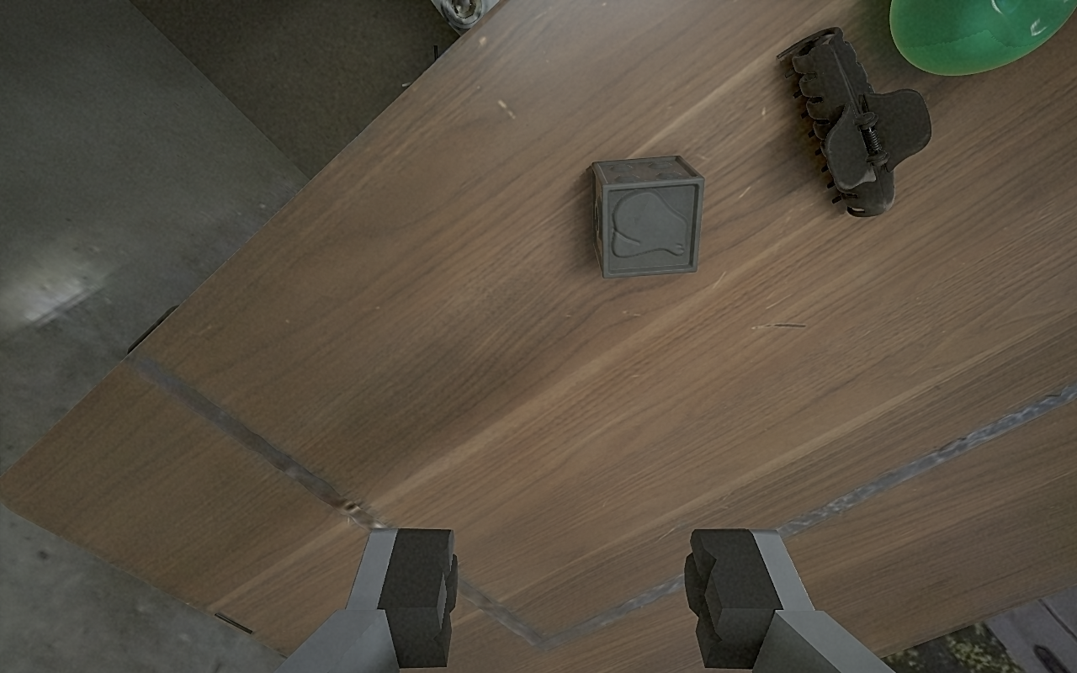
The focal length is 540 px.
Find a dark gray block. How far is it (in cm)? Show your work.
Pixel: (635, 230)
Edge pixels: (593, 218), (701, 215)
Apparent size = sqrt((701 - 593)^2 + (218 - 215)^2) = 108 px
Physical size ≈ 6.4 cm
Distance from the camera = focal length * physical size / apparent size = 540 * 6.4 / 108 = 32.0 cm
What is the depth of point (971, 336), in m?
0.392
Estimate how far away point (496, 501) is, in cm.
47.2
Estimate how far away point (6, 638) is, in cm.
42.7
